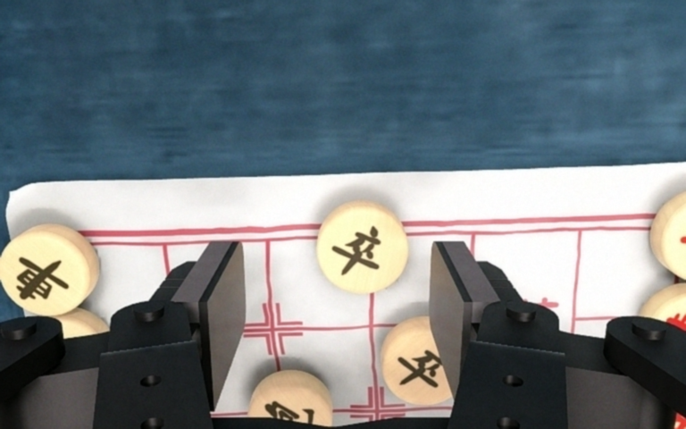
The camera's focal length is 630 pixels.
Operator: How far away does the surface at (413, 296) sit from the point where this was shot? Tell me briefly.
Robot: The camera sees the surface at (413, 296) at a depth of 187 millimeters.
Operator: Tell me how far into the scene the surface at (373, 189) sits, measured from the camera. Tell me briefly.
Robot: In camera coordinates, the surface at (373, 189) has a depth of 178 millimeters.
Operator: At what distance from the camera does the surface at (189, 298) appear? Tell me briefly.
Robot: The surface at (189, 298) appears at a camera distance of 112 millimeters.
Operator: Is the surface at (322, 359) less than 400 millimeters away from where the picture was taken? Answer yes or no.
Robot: yes
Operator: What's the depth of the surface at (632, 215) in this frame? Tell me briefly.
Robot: In camera coordinates, the surface at (632, 215) has a depth of 180 millimeters.
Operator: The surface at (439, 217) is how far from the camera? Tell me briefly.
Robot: The camera sees the surface at (439, 217) at a depth of 180 millimeters.
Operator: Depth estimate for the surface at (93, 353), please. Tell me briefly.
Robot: The estimated depth of the surface at (93, 353) from the camera is 101 millimeters.
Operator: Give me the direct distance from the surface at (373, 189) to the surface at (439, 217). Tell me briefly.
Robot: The distance separating the surface at (373, 189) and the surface at (439, 217) is roughly 21 millimeters.
